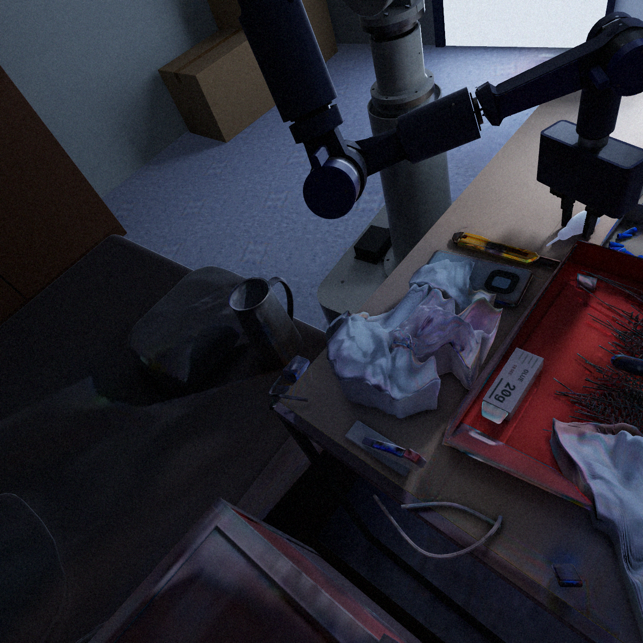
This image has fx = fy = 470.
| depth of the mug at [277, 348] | 1.04 meters |
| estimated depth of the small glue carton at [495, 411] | 0.59 meters |
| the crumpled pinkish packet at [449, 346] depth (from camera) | 0.62 meters |
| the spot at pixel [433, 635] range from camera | 0.72 meters |
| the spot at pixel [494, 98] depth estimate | 0.57 meters |
